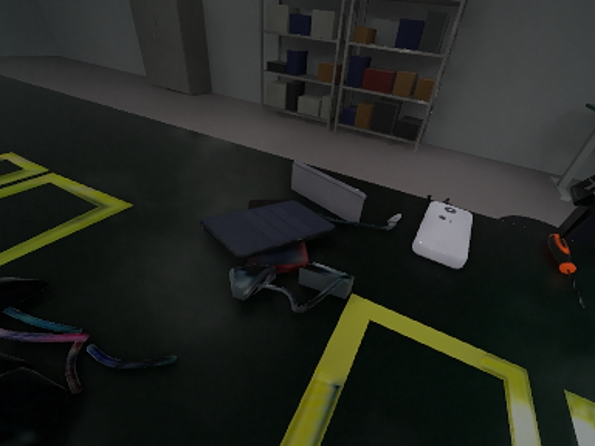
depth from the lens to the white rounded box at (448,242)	38.6 cm
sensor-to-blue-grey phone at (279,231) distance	39.1 cm
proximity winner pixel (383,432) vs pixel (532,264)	Pixel (383,432)
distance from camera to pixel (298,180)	51.7 cm
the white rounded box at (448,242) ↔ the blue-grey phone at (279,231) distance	24.9 cm
